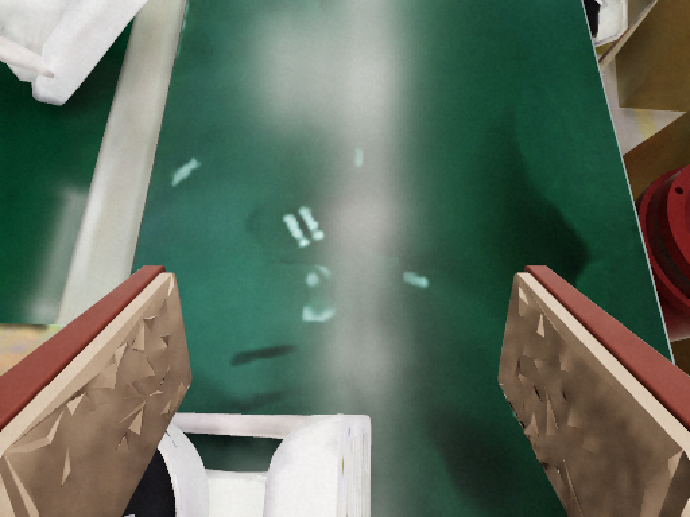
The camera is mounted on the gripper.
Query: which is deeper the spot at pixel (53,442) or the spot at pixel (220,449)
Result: the spot at pixel (220,449)
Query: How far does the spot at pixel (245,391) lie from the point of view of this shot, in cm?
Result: about 26.3 centimeters
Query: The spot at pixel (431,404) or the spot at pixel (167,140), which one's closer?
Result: the spot at pixel (431,404)
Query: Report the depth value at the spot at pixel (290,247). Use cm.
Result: about 29.8 centimeters
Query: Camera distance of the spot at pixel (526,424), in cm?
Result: about 6.5 centimeters
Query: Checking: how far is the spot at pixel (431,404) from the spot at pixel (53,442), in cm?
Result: about 25.1 centimeters
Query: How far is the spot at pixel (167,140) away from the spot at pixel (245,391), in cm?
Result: about 19.8 centimeters
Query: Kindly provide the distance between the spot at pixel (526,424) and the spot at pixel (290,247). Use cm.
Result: about 24.5 centimeters
